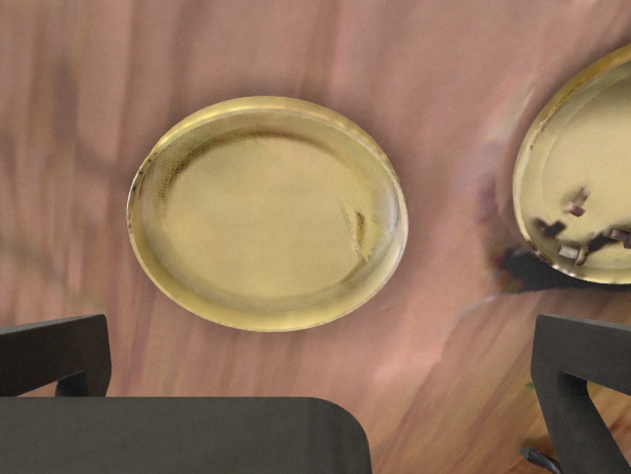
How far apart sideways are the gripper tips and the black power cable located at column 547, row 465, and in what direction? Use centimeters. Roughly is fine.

8 centimeters right.

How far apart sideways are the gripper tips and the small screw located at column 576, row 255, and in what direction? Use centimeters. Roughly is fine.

7 centimeters right.

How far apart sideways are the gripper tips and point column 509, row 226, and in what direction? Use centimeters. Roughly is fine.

5 centimeters right.

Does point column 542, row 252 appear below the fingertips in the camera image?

No.

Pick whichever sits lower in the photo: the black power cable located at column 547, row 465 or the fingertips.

The black power cable located at column 547, row 465.

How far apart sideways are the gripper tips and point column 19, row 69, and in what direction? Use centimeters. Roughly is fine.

7 centimeters left.

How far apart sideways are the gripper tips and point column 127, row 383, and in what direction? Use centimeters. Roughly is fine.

6 centimeters left.

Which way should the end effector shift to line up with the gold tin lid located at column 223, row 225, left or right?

Left.

